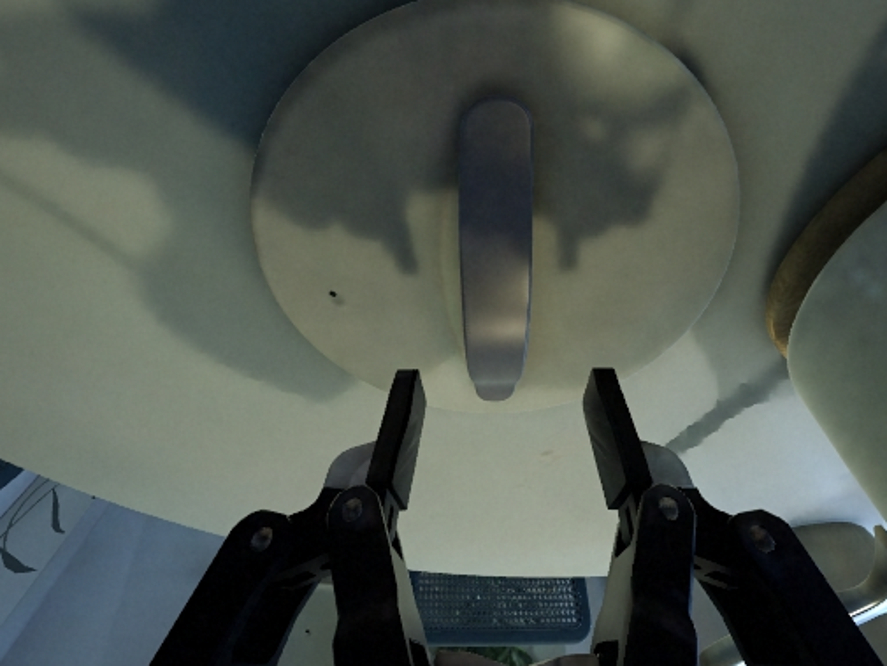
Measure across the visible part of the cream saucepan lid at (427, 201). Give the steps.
Actual span ~ 17.8 cm
Edges: (249, 201), (739, 201)
Apparent span = 739 - 249 = 490 px
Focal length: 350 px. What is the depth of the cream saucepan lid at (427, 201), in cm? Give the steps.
Distance from the camera = focal length * actual span / apparent span = 350 * 17.8 / 490 = 12.7 cm
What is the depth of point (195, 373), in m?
0.224
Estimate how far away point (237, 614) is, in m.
0.068
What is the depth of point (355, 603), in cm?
6.9
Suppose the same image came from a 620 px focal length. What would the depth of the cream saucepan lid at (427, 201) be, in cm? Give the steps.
Distance from the camera = focal length * actual span / apparent span = 620 * 17.8 / 490 = 22.5 cm
